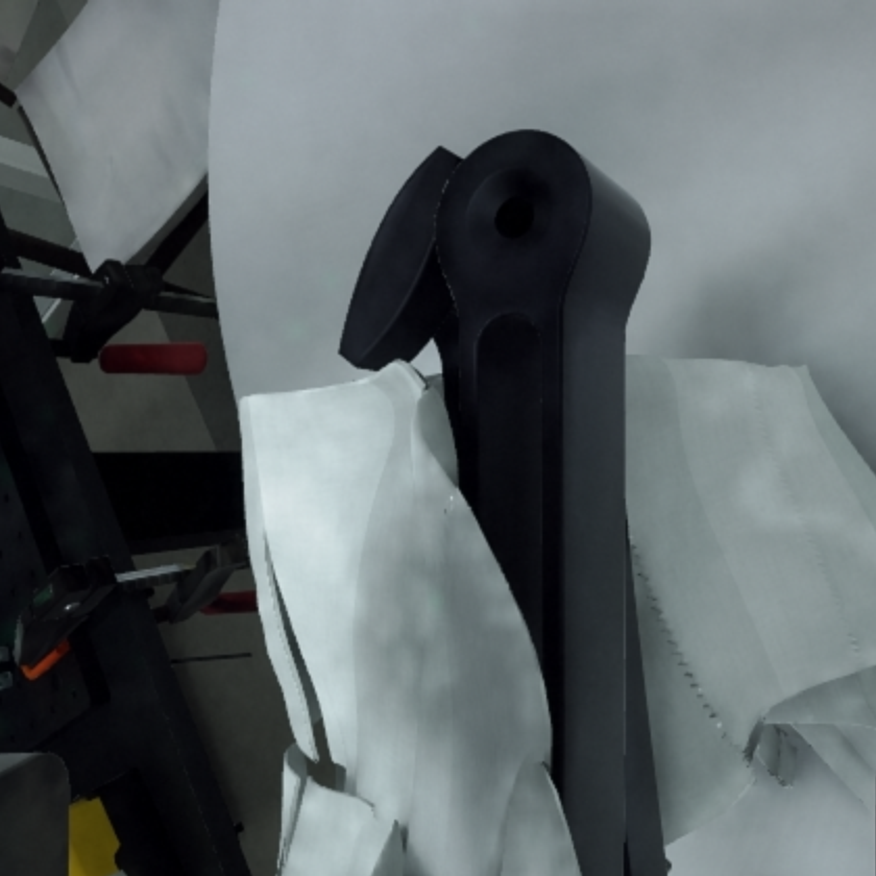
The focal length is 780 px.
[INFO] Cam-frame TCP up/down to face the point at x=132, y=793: down
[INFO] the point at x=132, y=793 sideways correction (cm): left by 20
